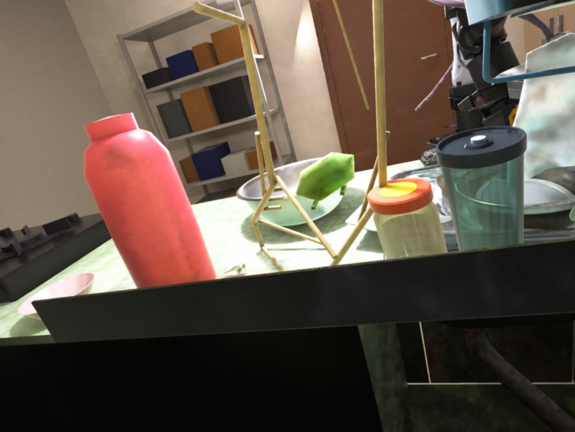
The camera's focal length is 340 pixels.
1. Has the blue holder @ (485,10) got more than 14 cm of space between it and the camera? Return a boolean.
True
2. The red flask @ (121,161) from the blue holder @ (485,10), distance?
My estimate is 42.1 cm.
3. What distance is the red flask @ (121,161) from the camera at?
43.9 cm from the camera.
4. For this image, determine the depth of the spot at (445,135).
About 91.3 cm.
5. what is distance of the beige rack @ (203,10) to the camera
Depth: 30.0 cm.
